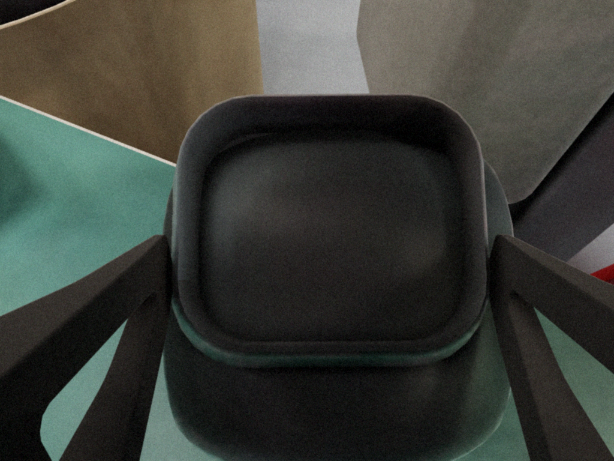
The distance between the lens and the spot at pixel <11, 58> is 498 millimetres.
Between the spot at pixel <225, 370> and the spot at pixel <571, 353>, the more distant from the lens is the spot at pixel <571, 353>.
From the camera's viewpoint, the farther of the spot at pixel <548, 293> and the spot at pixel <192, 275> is the spot at pixel <192, 275>.
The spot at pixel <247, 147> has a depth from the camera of 142 millimetres.
